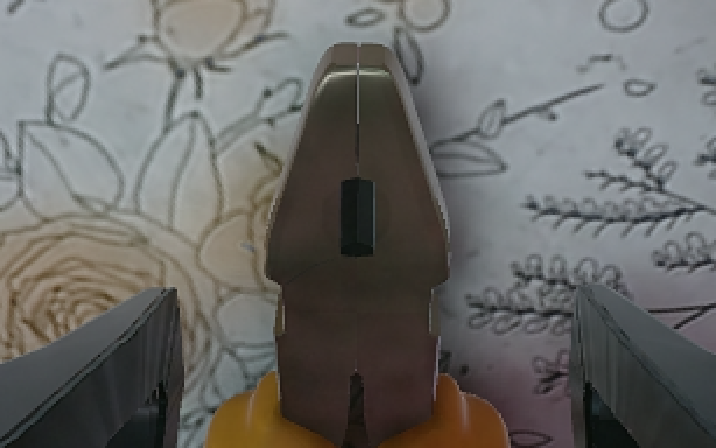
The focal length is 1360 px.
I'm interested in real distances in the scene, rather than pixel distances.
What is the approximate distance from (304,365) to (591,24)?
63 mm

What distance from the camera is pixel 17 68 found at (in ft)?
0.641

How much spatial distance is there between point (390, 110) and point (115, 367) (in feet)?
0.188

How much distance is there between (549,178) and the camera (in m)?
0.201

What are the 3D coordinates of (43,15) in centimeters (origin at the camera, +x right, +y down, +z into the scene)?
(-4.4, -2.9, 19.1)

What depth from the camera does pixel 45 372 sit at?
0.128 meters

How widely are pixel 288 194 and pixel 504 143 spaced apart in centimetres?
3.5

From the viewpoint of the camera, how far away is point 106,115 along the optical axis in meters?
0.199

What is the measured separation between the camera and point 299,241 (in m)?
0.188

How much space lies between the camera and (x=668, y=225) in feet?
0.671

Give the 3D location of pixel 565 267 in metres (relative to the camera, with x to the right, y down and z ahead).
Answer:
(0.032, 0.007, 0.209)

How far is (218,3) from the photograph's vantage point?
190 millimetres

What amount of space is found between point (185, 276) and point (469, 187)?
0.152ft

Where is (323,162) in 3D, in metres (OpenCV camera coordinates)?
(-0.005, -0.008, 0.181)

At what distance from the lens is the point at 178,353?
0.567ft

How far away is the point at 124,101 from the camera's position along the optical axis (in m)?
0.197
